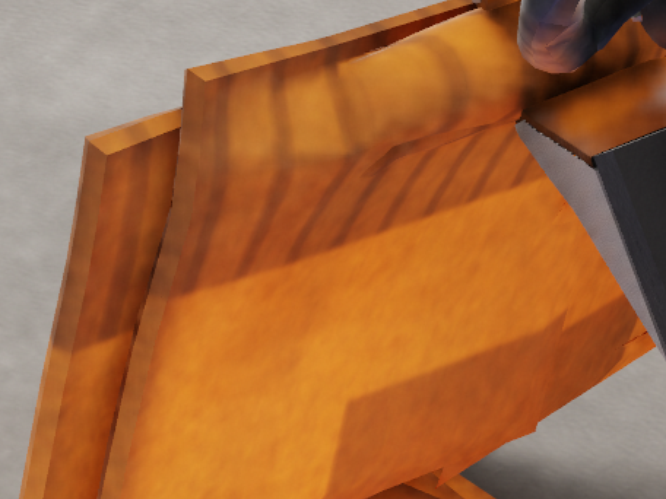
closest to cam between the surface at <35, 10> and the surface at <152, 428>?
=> the surface at <152, 428>
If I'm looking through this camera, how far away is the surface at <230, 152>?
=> 48.6cm
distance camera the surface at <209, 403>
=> 51.8cm
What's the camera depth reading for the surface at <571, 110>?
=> 47.2cm
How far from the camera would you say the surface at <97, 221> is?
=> 48.9cm
